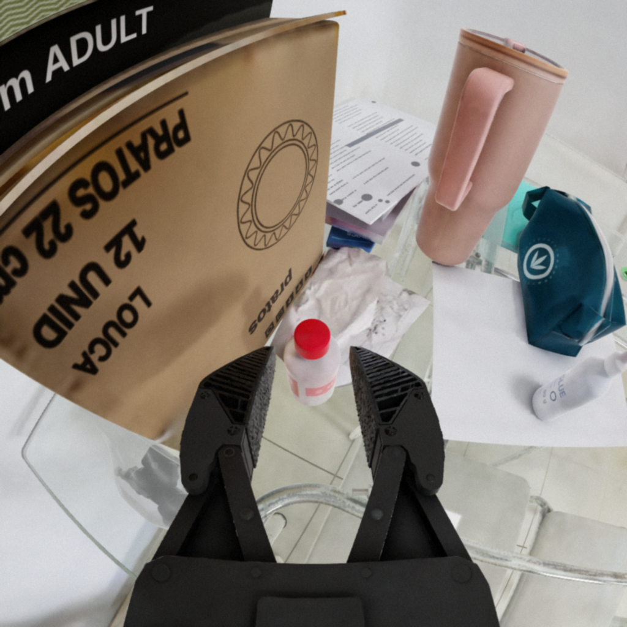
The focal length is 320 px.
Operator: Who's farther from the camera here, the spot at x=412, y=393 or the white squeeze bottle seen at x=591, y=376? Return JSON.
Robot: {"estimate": "white squeeze bottle seen at x=591, y=376"}
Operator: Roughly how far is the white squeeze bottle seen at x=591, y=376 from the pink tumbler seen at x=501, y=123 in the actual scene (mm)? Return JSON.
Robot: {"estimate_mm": 222}
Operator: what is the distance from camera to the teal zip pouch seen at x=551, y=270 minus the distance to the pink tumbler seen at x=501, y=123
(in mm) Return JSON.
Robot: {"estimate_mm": 101}
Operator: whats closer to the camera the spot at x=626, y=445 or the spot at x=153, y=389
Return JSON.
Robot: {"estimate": "spot at x=153, y=389"}
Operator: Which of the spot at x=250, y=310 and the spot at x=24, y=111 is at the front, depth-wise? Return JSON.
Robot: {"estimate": "spot at x=24, y=111"}
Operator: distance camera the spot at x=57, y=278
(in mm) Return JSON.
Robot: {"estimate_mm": 86}
